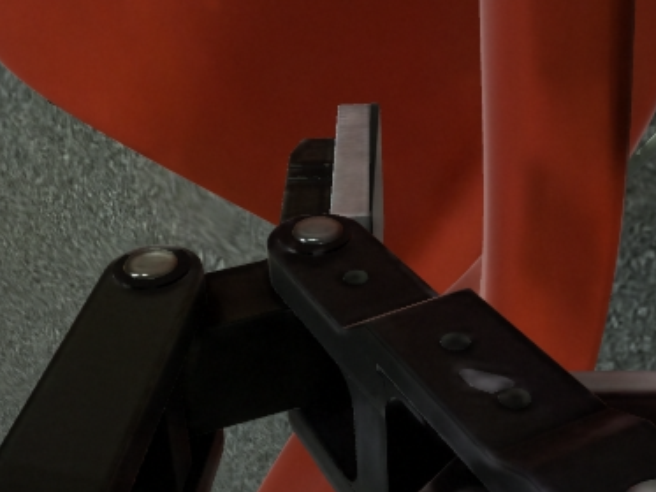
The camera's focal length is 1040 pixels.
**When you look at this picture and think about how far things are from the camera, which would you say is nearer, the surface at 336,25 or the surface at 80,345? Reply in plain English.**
Of the surface at 336,25 and the surface at 80,345, the one in front from the camera's view is the surface at 80,345.

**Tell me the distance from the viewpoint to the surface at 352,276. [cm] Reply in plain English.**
The distance from the camera to the surface at 352,276 comes out to 11.1 cm.

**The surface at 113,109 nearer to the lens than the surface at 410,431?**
No

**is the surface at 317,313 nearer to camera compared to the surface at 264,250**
Yes

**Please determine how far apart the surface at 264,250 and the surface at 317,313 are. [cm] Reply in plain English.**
Straight-line distance, the surface at 264,250 to the surface at 317,313: 121.9 cm.

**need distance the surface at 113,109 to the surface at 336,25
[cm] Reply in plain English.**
The 3D distance between the surface at 113,109 and the surface at 336,25 comes to 17.0 cm.

